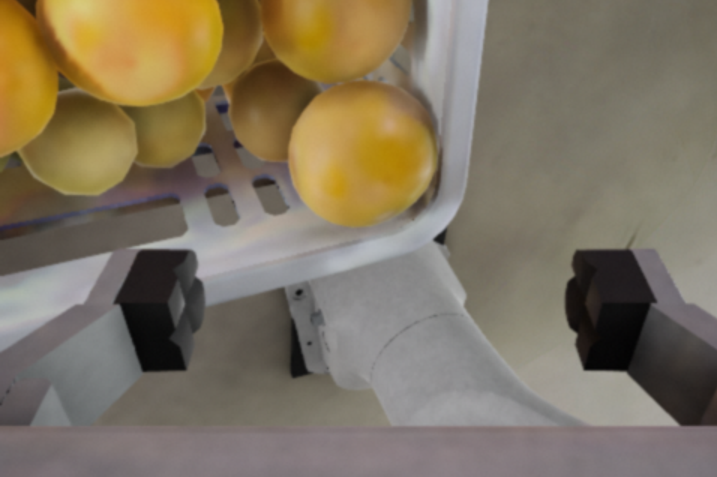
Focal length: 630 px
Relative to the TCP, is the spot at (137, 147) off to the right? nope
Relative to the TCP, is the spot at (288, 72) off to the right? nope
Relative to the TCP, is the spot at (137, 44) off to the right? nope
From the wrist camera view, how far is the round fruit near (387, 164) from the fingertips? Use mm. 130 mm
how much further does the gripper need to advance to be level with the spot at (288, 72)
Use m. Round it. 0.17 m
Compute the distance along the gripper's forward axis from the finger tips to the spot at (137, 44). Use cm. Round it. 10 cm
